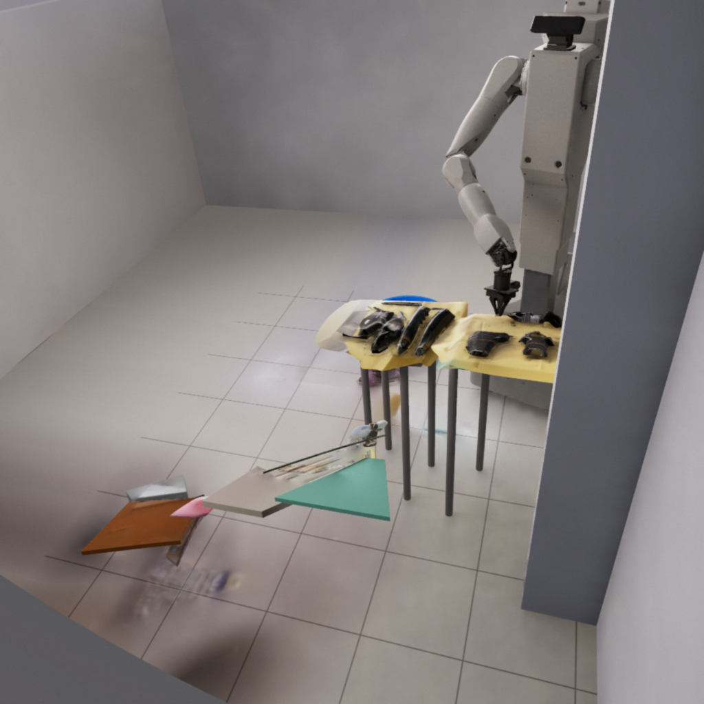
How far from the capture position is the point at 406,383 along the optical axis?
225.0cm

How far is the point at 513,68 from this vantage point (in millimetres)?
2346

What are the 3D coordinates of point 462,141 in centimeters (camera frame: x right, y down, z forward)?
(42.1, -80.2, 237.4)

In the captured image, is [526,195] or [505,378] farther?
[505,378]

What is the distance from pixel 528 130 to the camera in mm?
2339

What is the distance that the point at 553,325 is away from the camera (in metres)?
2.18

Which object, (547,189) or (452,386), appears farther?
(547,189)

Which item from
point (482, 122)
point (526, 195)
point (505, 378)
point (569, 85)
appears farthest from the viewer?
point (505, 378)

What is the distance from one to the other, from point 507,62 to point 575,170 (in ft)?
1.58

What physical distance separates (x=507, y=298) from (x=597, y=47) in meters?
0.95

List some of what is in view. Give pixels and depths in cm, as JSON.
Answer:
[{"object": "long black hull", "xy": [446, 317], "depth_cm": 232.2}, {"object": "black model shell", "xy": [548, 314], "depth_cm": 217.4}, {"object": "black pointed hull", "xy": [385, 334], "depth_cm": 218.8}]

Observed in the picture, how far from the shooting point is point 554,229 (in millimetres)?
2547

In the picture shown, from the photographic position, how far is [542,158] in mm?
2361

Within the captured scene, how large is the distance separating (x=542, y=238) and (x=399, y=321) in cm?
77.0

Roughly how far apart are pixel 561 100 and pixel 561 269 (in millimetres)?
895

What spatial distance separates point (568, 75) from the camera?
215.7 centimetres

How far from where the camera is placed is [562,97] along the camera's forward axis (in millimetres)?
2207

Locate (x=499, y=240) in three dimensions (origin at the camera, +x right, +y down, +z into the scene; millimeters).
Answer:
(523, -394, 2208)
